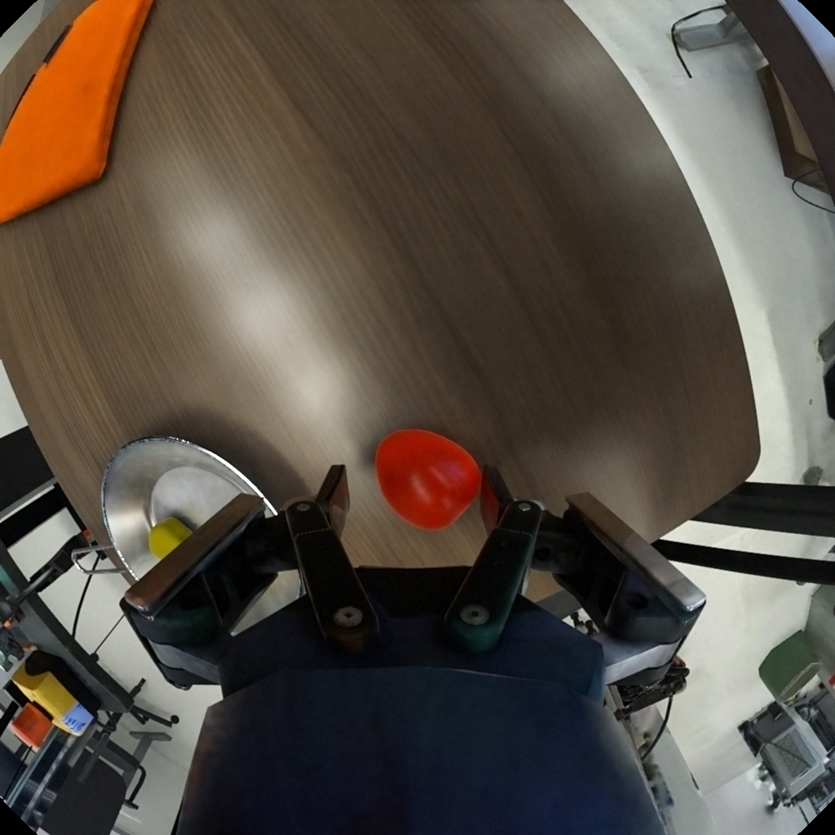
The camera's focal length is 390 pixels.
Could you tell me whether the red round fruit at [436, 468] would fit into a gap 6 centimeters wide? yes
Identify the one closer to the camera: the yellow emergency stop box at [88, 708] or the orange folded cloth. the orange folded cloth
